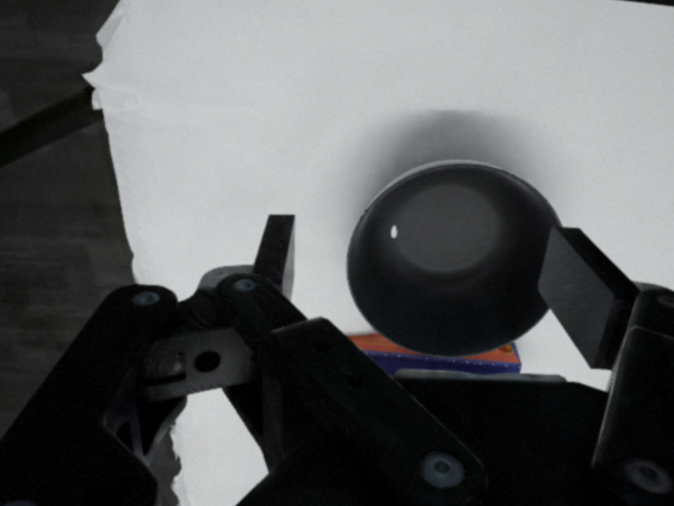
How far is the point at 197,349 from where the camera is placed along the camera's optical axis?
4.15 inches

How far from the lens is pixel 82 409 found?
77 mm

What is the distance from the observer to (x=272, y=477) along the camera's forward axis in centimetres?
7.2

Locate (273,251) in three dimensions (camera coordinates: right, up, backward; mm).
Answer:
(-15, 0, -130)

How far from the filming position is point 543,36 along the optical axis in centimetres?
37.9

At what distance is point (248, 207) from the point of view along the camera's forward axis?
47.4 centimetres

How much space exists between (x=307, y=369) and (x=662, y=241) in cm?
49.1

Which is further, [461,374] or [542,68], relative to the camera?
[542,68]

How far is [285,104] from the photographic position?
404 mm

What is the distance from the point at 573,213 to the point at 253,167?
277 millimetres

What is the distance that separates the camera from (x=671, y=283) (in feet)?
1.631

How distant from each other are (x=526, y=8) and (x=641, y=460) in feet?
1.207

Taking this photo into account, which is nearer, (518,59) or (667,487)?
(667,487)

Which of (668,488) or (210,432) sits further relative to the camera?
(210,432)

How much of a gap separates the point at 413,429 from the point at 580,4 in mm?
383

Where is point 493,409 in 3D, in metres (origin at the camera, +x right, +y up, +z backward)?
(0.024, -0.024, -0.084)

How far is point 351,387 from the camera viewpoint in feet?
0.256
